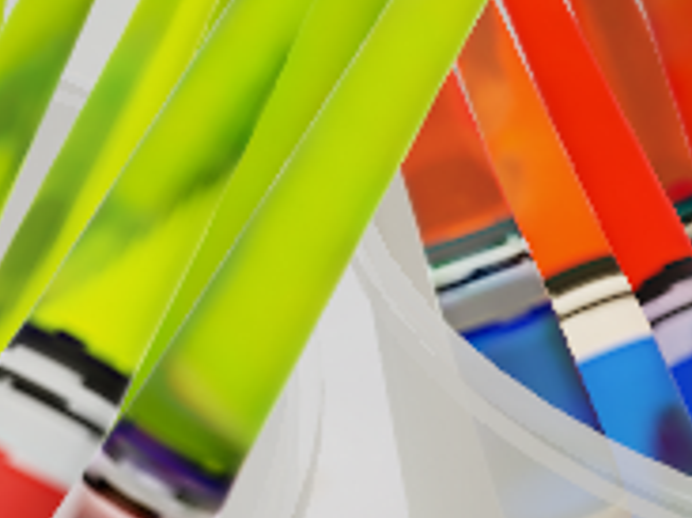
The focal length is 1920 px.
Could you estimate how far the spot at (x=194, y=111) is from the camera, in cm?
12.5
Could you estimate how far the spot at (x=584, y=172) is from the camera, in cm?
16.3
Could you estimate how far the spot at (x=13, y=349) is from the camera, in cm?
12.3
Could you estimate how far the spot at (x=674, y=259) is from the camera, in cm?
15.9
Could you estimate how far the spot at (x=262, y=319) is from the camera, in cm?
11.5
Could you estimate how far the spot at (x=470, y=296) is from the camera, in cm?
15.0
The spot at (x=32, y=432) — depth, in cm?
12.0
How far is it from the spot at (x=674, y=259) over to the spot at (x=470, y=296), in cm?
2.0
